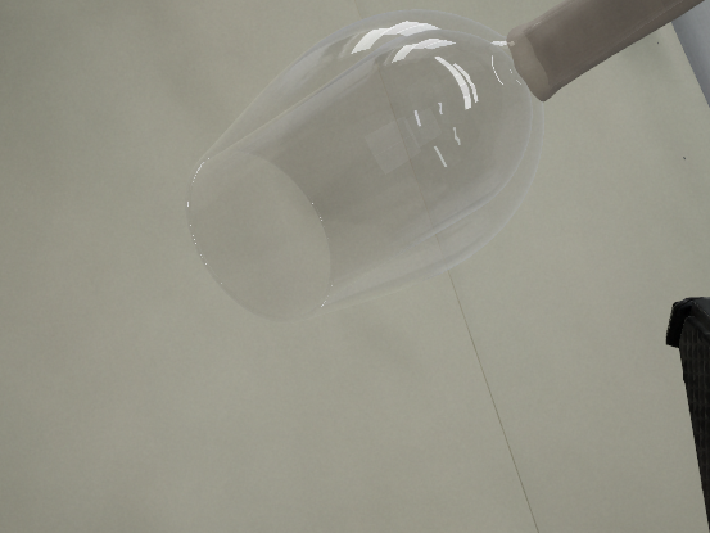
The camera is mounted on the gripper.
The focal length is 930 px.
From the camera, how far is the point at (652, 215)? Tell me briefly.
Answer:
It's roughly 0.513m from the lens.
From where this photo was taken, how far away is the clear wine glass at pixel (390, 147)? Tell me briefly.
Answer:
0.210m or so.
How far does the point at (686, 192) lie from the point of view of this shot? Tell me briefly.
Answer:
I'd estimate 0.568m.
